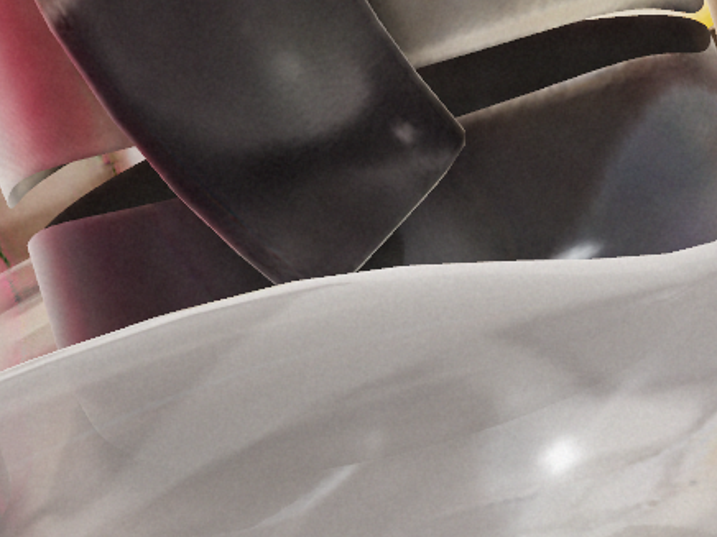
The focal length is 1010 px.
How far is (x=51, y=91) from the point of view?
155 millimetres

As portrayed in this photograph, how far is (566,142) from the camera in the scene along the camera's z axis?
0.508 feet

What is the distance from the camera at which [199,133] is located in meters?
0.124

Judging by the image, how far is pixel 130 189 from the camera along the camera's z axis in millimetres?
271

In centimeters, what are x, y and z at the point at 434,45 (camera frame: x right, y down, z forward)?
(1.1, -3.2, 14.4)

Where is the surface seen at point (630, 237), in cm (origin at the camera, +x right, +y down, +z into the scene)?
(4.4, -0.5, 16.3)

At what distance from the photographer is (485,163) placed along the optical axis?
0.494ft

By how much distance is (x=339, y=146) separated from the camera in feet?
0.414

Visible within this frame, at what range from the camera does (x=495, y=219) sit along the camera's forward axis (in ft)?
0.502

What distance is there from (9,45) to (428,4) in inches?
2.62

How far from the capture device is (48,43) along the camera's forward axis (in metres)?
0.151

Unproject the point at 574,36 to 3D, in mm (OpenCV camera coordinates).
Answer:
(58, -62, 270)

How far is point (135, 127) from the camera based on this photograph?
0.412ft
